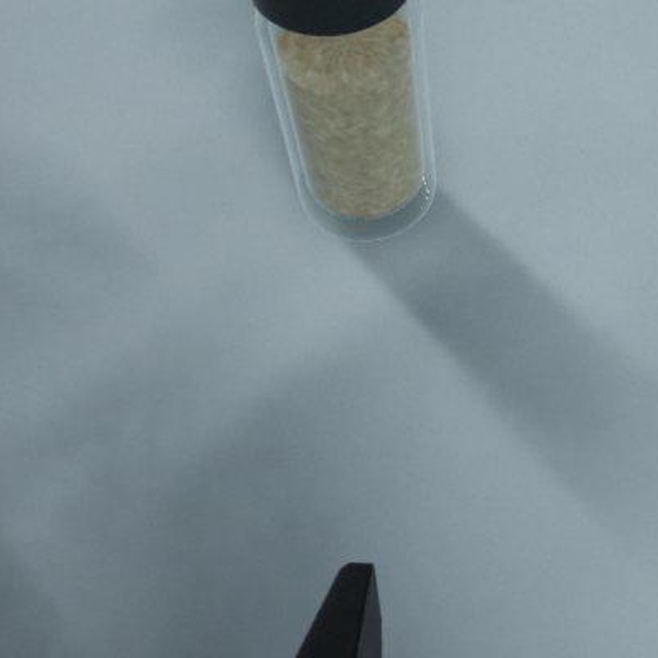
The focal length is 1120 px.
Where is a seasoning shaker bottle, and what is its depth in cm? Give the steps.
Pixel: (339, 102)
Edges: (281, 123), (430, 110)
Apparent size = sqrt((430 - 281)^2 + (123 - 110)^2) = 150 px
Physical size ≈ 3.7 cm
Depth = focal length * physical size / apparent size = 1120 * 3.7 / 150 = 27.6 cm
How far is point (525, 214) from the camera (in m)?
0.312
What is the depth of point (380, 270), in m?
0.303
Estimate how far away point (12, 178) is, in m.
0.319
